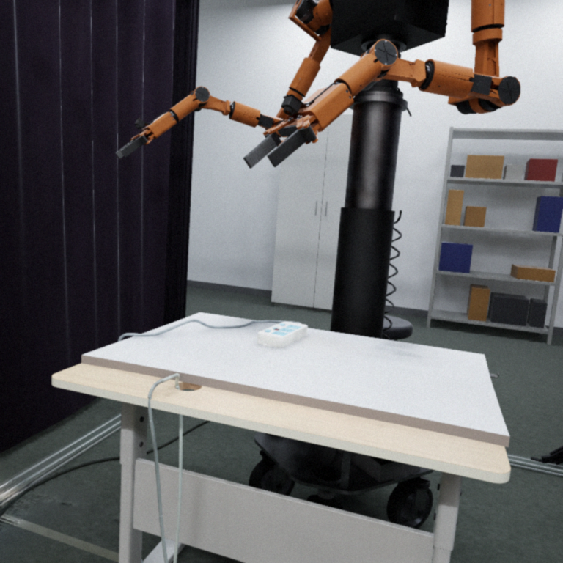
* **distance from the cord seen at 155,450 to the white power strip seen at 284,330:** 0.45 meters
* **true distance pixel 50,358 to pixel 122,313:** 0.56 meters
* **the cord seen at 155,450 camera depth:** 0.85 meters
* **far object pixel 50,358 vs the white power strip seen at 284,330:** pixel 50,358
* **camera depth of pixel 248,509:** 1.01 meters
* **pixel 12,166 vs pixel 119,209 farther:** pixel 119,209
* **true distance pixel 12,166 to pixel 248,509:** 1.38 meters
